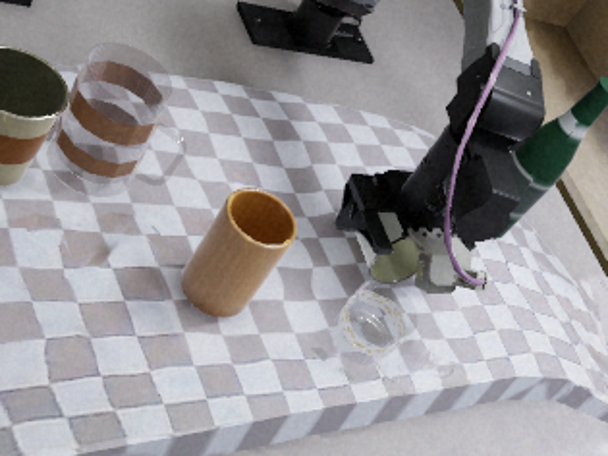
Find the distance between the spot at pixel (x=10, y=87) and the camera. (in millimeters) Number only.
870
how far is the clear ribbed cup seen at (x=377, y=325) from the tan bamboo cup seen at (x=244, y=225) in real life
(in millimeters) Number only.
190
From the camera, how far is the clear mug seen at (x=116, y=113), in millimeters? Number only.
840
